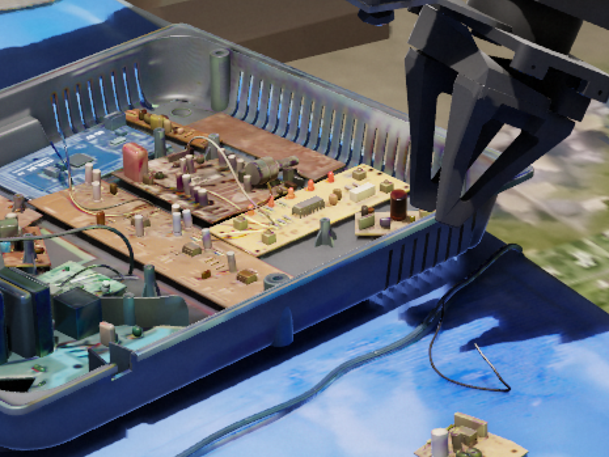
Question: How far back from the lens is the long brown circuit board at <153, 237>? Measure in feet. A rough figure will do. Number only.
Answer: 5

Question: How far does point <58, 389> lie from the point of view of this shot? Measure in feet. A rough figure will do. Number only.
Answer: 5

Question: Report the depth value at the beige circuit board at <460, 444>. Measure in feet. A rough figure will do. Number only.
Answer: 5

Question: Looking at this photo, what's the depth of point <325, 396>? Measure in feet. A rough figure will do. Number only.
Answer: 5

